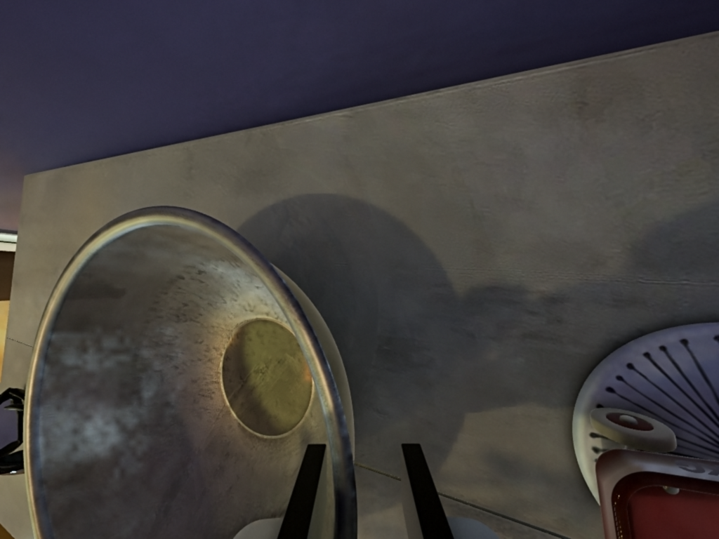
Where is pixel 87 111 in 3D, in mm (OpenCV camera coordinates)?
(-221, -128, 194)

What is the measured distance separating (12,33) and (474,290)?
28.8cm

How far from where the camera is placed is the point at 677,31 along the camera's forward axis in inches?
4.74

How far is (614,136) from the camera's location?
0.358ft

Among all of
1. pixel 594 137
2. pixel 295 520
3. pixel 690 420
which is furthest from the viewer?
pixel 594 137

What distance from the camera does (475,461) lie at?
12.1cm

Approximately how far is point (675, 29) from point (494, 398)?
8.09 inches

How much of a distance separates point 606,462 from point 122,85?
12.62 inches

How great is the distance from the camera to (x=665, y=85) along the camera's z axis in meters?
0.104

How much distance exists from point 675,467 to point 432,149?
0.497 ft

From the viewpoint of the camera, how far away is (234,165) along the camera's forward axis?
192 millimetres

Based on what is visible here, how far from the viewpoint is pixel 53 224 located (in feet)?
0.961

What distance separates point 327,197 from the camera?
16.0cm

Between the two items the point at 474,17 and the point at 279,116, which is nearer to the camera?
the point at 474,17

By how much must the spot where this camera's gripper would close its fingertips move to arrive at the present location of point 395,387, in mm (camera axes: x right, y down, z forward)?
(19, -7, 48)

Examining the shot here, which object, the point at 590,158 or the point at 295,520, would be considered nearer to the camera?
the point at 295,520

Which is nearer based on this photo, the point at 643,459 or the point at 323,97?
the point at 643,459

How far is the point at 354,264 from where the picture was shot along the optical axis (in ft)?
0.493

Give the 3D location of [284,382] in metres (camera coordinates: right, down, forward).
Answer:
(-0.051, 0.076, 0.162)

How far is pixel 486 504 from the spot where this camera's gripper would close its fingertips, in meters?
0.079

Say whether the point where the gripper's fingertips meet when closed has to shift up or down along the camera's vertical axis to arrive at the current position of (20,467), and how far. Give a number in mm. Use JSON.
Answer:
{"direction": "down", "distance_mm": 111}

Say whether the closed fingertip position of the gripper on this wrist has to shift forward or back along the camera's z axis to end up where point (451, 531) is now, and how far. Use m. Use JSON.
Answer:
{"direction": "back", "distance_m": 0.033}

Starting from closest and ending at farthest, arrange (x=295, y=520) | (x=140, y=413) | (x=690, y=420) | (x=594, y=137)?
(x=295, y=520), (x=690, y=420), (x=594, y=137), (x=140, y=413)

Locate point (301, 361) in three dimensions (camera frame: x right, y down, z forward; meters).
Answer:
(-0.038, 0.061, 0.158)

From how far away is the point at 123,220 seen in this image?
0.109m

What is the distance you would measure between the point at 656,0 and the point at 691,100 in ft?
0.167

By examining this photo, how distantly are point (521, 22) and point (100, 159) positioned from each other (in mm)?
394
